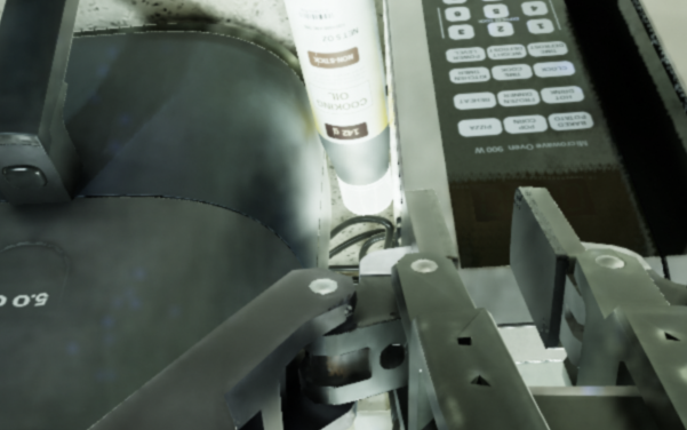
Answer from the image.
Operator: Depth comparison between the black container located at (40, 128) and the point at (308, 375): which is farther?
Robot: The black container located at (40, 128) sits farther back.
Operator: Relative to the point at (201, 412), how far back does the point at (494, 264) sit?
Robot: I'd say 15.8 centimetres.
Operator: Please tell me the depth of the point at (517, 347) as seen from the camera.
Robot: Maybe 25.1 centimetres.
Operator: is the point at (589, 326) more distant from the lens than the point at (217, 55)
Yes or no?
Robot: No.
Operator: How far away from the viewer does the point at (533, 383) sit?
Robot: That's 27.6 centimetres.
